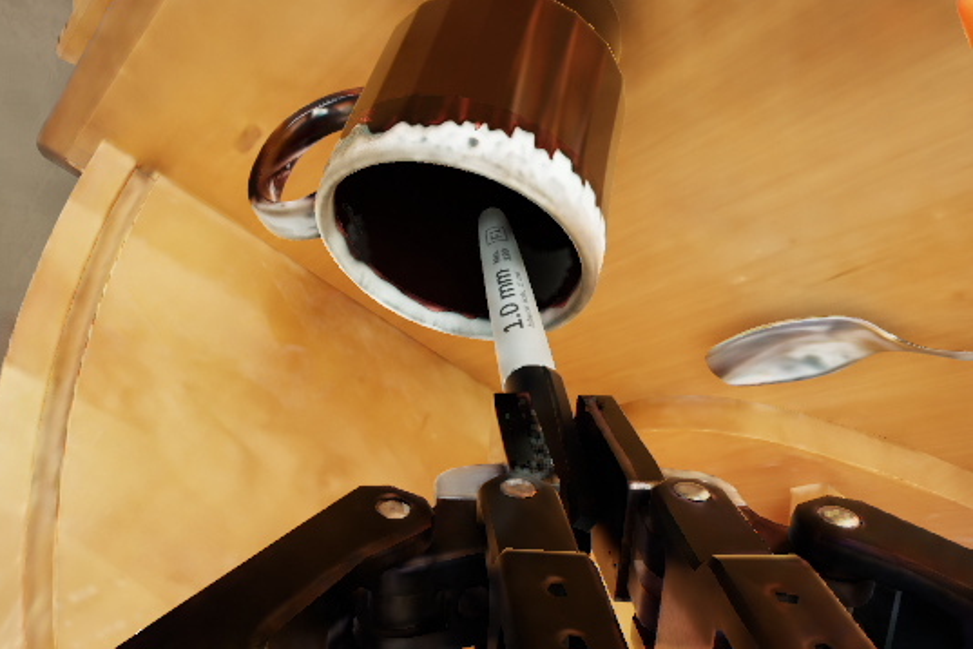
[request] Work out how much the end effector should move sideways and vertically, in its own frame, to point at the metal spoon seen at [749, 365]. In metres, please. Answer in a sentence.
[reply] It's 0.114 m right and 0.050 m down in the gripper's frame.
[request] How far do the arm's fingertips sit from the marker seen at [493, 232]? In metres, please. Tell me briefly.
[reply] Approximately 0.086 m.
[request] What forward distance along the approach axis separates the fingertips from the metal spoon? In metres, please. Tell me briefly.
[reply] That'd be 0.174 m.
